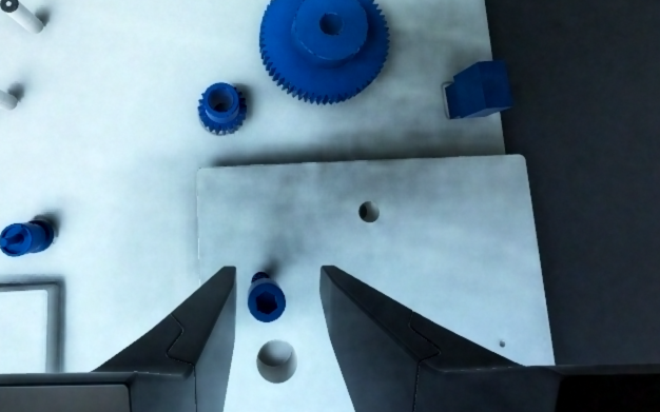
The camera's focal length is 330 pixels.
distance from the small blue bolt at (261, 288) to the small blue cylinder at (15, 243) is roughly 10.2 cm
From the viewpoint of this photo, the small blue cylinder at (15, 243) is 10.8 cm away.
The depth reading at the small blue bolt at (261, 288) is 11.1 cm.
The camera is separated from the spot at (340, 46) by 14.1 cm.
